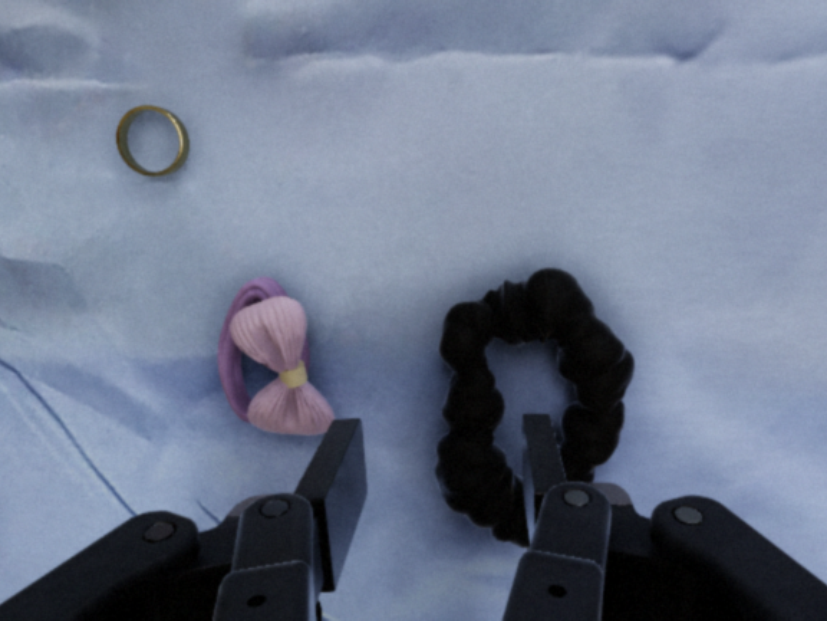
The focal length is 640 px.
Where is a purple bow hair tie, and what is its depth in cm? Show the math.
Pixel: (286, 410)
Opposite edges: (245, 284), (287, 433)
Size in the image = √((287 − 245)² + (433 − 284)²) = 155 px
Real size ≈ 5.1 cm
Distance = focal length × real size ÷ size in the image = 640 × 5.1 ÷ 155 = 21.1 cm
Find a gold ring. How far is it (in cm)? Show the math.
Pixel: (124, 145)
Opposite edges: (116, 140), (189, 140)
Size in the image = 189 − 116 = 73 px
Real size ≈ 2.4 cm
Distance = focal length × real size ÷ size in the image = 640 × 2.4 ÷ 73 = 21.0 cm
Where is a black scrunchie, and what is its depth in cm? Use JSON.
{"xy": [478, 498], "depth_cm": 20.7}
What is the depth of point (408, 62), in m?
0.210
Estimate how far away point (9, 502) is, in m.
0.234
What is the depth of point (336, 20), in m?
0.208
